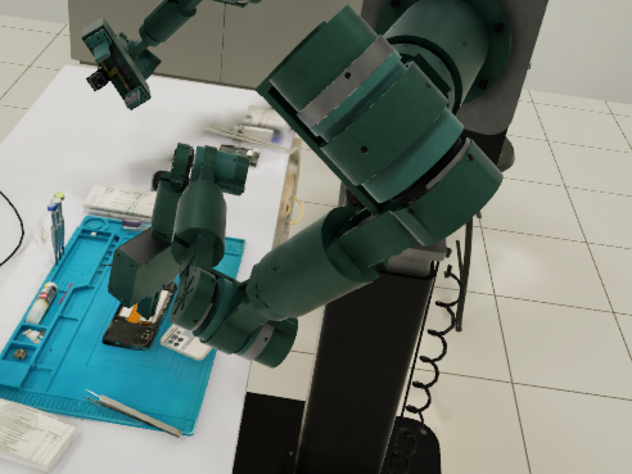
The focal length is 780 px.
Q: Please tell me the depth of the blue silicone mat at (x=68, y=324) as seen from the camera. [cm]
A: 122.0
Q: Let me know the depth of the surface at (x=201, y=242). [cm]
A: 85.2
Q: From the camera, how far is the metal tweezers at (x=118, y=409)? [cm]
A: 109.3
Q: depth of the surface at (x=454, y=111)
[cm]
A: 58.8
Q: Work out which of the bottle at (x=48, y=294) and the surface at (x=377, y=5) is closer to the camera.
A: surface at (x=377, y=5)
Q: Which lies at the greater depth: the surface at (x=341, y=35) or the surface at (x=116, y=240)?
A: surface at (x=116, y=240)
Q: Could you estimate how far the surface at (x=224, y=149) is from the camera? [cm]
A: 171.3
